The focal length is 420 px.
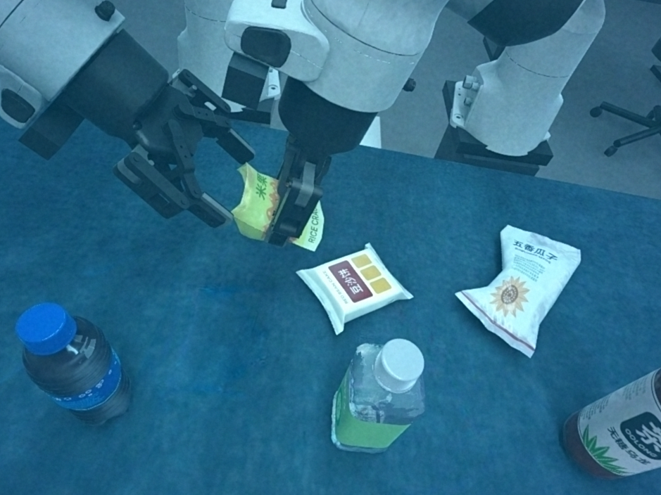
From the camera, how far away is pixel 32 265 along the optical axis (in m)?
0.49

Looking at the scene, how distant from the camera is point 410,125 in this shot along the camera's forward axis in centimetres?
206.7

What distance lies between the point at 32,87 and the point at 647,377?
0.54 metres

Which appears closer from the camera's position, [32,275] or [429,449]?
[429,449]

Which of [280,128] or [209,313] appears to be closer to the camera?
[209,313]

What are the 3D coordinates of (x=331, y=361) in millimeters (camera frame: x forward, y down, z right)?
(470, 127, 1)

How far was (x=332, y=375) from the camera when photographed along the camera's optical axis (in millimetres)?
461

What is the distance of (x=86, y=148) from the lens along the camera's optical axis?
61.7cm

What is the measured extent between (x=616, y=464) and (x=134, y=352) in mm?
483

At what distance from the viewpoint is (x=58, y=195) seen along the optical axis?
0.56 m

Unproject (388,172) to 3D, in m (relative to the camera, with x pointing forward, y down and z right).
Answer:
(0.683, -0.122, 0.094)

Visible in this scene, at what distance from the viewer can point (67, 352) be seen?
29.8 cm

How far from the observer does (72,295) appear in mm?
473

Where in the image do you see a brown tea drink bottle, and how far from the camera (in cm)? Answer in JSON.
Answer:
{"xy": [608, 432], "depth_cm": 38.8}

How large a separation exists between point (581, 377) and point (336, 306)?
0.999 ft

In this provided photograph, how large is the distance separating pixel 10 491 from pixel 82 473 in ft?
0.18

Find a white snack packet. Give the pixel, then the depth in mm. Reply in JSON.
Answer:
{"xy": [529, 290], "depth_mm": 524}

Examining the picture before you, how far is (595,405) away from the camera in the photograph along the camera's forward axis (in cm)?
41.7

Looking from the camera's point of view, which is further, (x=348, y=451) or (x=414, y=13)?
(x=348, y=451)
